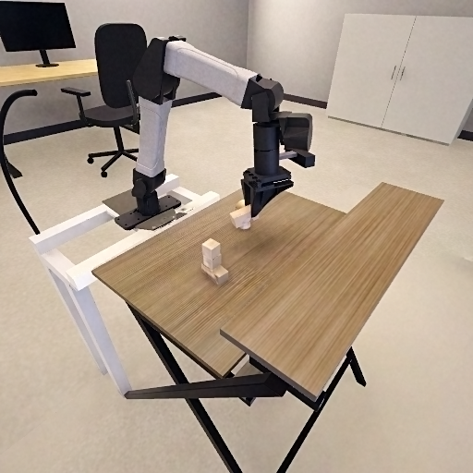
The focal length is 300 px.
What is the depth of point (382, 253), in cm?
56.3
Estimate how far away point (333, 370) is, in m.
0.377
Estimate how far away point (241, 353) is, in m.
0.533
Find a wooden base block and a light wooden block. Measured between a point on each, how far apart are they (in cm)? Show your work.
Wooden base block: pixel (219, 274), depth ≈ 65.5 cm
Light wooden block: pixel (210, 250), depth ≈ 63.6 cm
Gap in the image plane ≈ 5.7 cm
Depth gap = 65.5 − 63.6 = 1.9 cm
Straight-line distance = √(gap in the image plane² + depth gap²) = √(5.7² + 1.9²) = 6.0 cm
